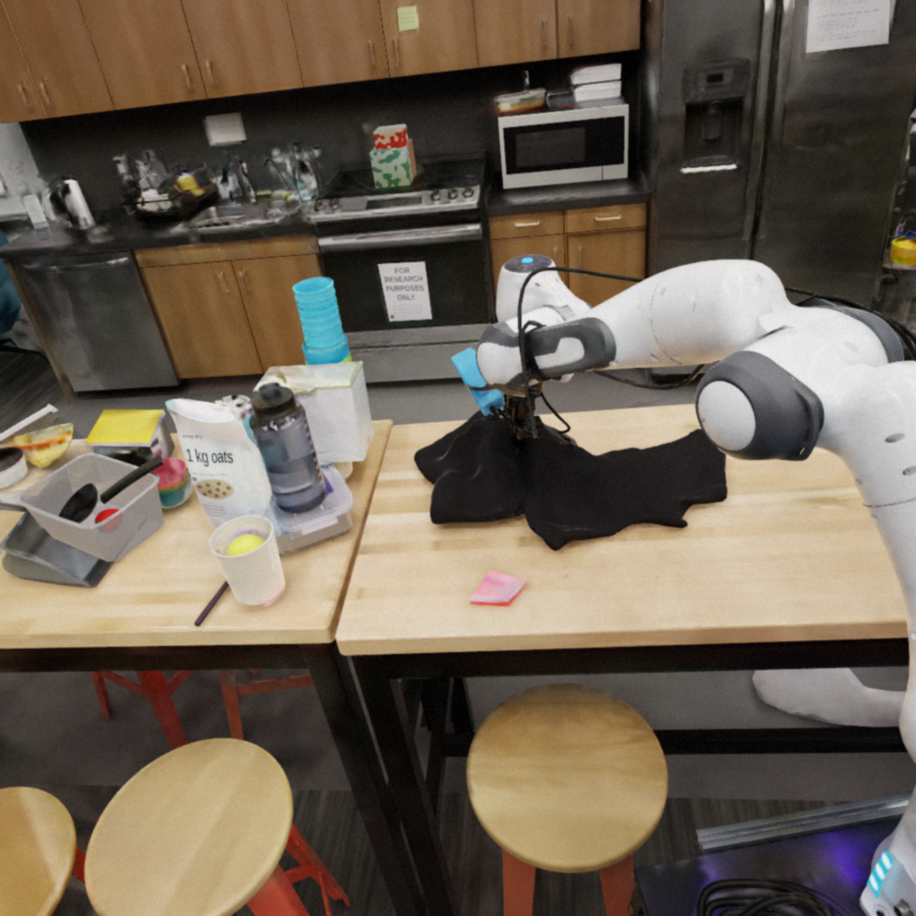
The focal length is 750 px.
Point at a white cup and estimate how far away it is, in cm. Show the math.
Position in the image: (256, 588)
Endpoints: (232, 519), (273, 601)
Apparent size = √((273 - 232)² + (601 - 519)²) = 92 px
True size ≈ 14.6 cm
Depth = focal length × true size / apparent size = 750 × 14.6 / 92 = 119.0 cm
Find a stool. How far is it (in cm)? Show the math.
Position in the image: (584, 762)
Endpoints: (470, 799), (666, 799)
Apparent size = 666 - 470 = 196 px
True size ≈ 30.8 cm
Depth = focal length × true size / apparent size = 750 × 30.8 / 196 = 117.9 cm
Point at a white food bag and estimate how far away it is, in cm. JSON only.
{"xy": [223, 450], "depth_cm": 117.2}
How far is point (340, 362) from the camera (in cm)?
142.2
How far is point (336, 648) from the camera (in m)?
1.21
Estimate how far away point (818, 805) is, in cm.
184.8
